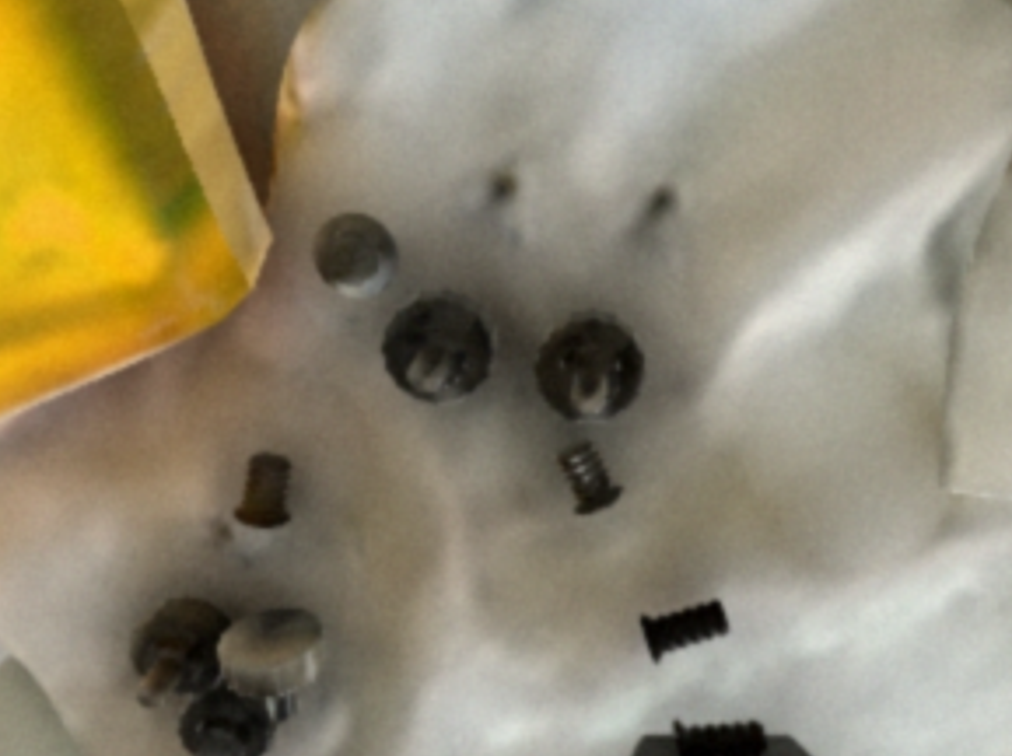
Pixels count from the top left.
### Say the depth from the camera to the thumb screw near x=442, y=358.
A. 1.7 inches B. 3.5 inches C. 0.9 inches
B

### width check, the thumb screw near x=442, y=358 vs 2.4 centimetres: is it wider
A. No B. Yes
A

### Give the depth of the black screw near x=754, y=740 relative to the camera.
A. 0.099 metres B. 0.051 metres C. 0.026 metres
A

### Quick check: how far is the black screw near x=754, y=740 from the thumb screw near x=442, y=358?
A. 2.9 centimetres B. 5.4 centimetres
B

